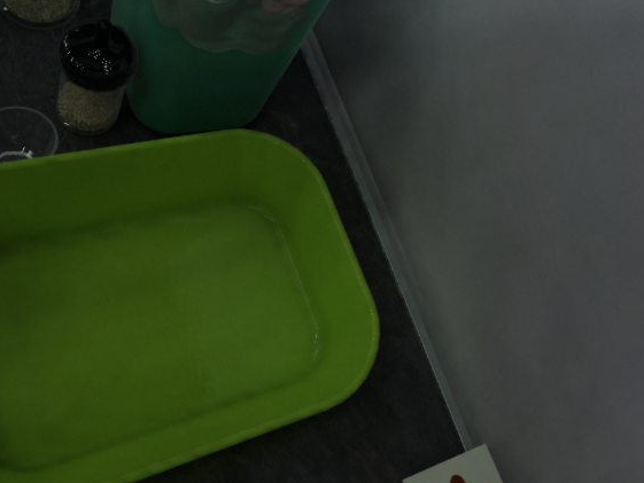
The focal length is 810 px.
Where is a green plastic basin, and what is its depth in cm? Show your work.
Pixel: (161, 351)
Endpoints: (72, 152), (188, 462)
Size in pixels = √((188 - 72)² + (462 - 152)²) = 331 px
Actual size ≈ 28.3 cm
Distance = focal length × actual size / size in pixels = 810 × 28.3 / 331 = 69.3 cm
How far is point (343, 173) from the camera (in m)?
0.92
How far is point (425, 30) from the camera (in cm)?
83.6
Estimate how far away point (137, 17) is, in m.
0.75
